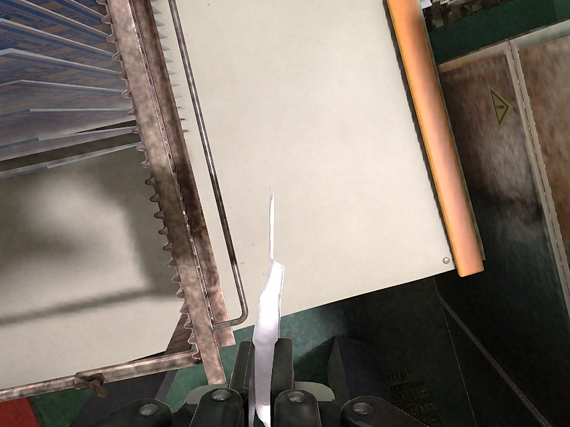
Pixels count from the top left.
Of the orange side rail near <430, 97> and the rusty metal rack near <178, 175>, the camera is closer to the rusty metal rack.
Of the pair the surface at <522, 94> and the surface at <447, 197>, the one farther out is the surface at <447, 197>.
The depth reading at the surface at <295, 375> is 155 centimeters.
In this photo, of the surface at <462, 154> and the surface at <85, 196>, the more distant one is the surface at <462, 154>.
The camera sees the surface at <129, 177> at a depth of 63 centimeters.
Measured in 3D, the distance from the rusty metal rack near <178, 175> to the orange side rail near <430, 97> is 31 centimeters.
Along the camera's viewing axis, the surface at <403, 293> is 150 centimeters out.
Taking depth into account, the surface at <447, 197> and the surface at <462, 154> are 20 centimeters apart.
